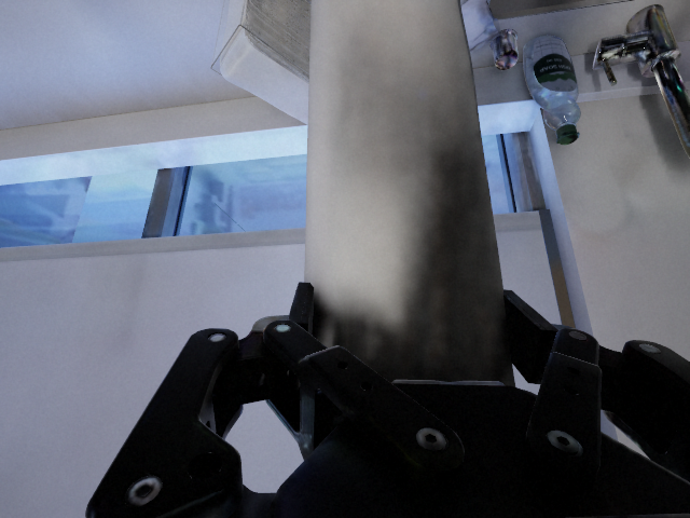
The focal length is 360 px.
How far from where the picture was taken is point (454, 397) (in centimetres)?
8.8

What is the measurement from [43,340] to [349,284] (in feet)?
3.061

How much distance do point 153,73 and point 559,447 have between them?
3.124ft

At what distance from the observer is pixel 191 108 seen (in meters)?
0.856

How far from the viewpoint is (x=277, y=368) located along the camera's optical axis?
0.108 m

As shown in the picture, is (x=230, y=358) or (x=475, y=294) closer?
(x=230, y=358)

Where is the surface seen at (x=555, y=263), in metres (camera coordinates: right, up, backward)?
(0.383, -0.009, -0.656)

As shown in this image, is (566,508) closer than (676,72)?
Yes

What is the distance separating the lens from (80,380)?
73.1 cm

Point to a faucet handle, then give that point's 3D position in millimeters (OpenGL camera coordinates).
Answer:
(605, 60), at (460, 350, -637)

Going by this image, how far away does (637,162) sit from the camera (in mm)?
647

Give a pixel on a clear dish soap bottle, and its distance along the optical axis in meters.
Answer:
(561, 84), 0.636 meters

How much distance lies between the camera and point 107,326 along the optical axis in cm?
76.6

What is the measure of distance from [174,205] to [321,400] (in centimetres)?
94.7

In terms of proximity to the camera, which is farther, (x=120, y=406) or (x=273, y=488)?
(x=120, y=406)

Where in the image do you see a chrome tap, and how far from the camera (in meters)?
(646,27), 0.627 meters

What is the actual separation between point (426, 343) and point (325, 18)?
0.565ft

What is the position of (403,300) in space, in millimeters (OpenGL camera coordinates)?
(20, -14, -123)

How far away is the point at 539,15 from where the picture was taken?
0.653 m

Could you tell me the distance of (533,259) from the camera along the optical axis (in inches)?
26.36
